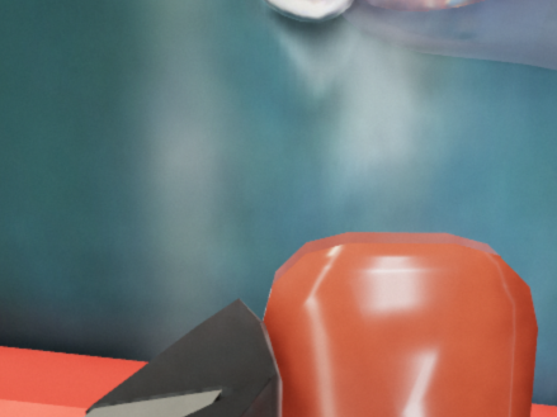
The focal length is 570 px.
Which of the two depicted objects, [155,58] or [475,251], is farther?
[155,58]

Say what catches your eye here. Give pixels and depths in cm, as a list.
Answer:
- orange-brown rounded square (396, 339): 6.4 cm

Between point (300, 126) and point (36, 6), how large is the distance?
0.065 meters

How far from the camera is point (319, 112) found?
0.130 meters

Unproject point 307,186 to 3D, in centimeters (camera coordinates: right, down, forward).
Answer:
(0.7, -0.5, 13.4)

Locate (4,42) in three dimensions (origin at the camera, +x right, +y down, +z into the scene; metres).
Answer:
(-0.062, -0.038, 0.131)

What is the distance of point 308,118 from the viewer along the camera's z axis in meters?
0.130

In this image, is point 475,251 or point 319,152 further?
point 319,152

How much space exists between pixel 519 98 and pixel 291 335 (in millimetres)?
91

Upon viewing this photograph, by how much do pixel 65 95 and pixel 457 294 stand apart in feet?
0.342

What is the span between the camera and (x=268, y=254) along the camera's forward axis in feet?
0.452

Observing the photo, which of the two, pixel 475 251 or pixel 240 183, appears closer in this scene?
pixel 475 251

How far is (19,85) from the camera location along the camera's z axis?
13.3 cm

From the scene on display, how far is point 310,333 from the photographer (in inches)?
2.56

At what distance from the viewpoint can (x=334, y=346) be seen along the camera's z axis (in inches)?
2.57

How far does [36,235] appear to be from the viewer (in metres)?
0.140

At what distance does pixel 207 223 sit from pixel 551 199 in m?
0.082

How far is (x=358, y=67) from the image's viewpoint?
0.127 meters
